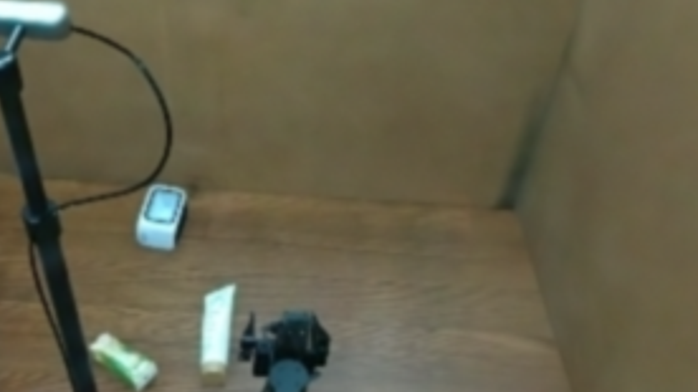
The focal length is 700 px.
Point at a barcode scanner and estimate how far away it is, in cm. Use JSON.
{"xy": [158, 221], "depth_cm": 156.9}
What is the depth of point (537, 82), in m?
1.52
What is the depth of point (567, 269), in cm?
139.5
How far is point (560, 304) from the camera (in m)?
1.43
